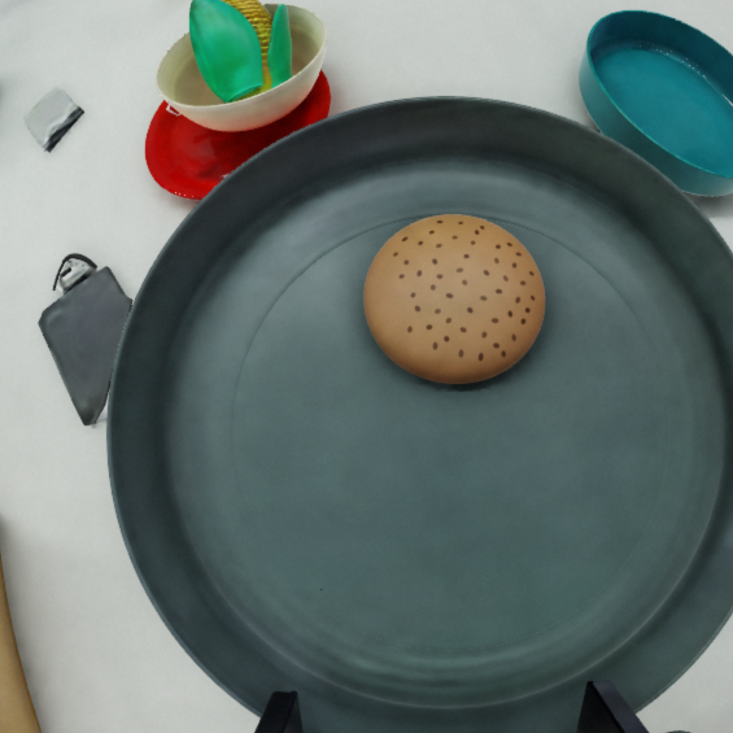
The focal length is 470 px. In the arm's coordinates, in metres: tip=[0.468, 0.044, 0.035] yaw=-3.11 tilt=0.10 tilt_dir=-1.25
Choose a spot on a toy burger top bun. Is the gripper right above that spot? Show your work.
Toy burger top bun: pixel (465, 332)
Where the gripper would land: (435, 645)
Error right in the picture ≈ 0.009 m
Error up in the picture ≈ 0.115 m
Picture right, in the arm's axes = (cos(yaw), sin(yaw)) = (cos(-3.11), sin(-3.11)) = (-1.000, -0.032)
Picture up, in the arm's axes = (-sin(yaw), cos(yaw)) = (0.032, -1.000)
Move = error right × picture right + error up × picture up = 0.009 × (-1.000, -0.032) + 0.115 × (0.032, -1.000) = (-0.005, -0.115) m
Target = tip + move = (0.468, 0.044) + (-0.005, -0.115) = (0.463, -0.071) m
Length of the move = √((-0.005)² + (-0.115)²) = 0.115 m
Lined up (within 0.02 m)? 0.115 ≥ 0.02, so no
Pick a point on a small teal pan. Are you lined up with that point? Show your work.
Small teal pan: pixel (638, 99)
Where the gripper would land: (435, 645)
Error right in the picture ≈ 0.112 m
Error up in the picture ≈ 0.250 m
Picture right, in the arm's axes = (cos(yaw), sin(yaw)) = (cos(-3.11), sin(-3.11)) = (-1.000, -0.032)
Picture up, in the arm's axes = (-sin(yaw), cos(yaw)) = (0.032, -1.000)
Move = error right × picture right + error up × picture up = 0.112 × (-1.000, -0.032) + 0.250 × (0.032, -1.000) = (-0.104, -0.254) m
Target = tip + move = (0.468, 0.044) + (-0.104, -0.254) = (0.364, -0.210) m
Length of the move = √((-0.104)² + (-0.254)²) = 0.274 m
Lined up (within 0.02 m)? 0.274 ≥ 0.02, so no
